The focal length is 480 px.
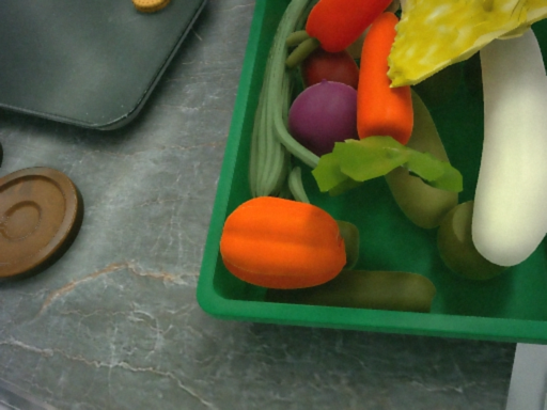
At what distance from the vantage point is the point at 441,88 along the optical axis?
383 millimetres

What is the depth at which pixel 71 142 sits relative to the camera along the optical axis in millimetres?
477

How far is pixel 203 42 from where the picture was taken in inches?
20.32

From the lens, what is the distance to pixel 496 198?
27.6 centimetres

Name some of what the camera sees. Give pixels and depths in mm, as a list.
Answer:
- orange carrot [386, 135]: 313 mm
- orange red vegetable [328, 24]: 379 mm
- orange pumpkin [297, 247]: 291 mm

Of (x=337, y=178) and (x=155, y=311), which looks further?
(x=155, y=311)

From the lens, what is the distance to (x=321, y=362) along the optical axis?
1.097 feet

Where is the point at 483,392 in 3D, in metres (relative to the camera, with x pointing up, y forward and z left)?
(-0.120, 0.308, -0.134)

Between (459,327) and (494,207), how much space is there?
0.070m

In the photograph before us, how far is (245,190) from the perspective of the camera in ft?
1.216

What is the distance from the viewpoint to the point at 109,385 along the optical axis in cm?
35.2

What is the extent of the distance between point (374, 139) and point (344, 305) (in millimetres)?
109

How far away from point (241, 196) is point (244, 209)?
6.1 cm

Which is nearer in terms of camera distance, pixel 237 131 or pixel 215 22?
pixel 237 131

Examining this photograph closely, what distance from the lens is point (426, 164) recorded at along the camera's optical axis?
264 mm

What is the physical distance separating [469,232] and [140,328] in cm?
24.8

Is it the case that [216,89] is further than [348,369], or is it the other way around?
[216,89]

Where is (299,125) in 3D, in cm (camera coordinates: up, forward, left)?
(5.8, 35.4, -1.9)
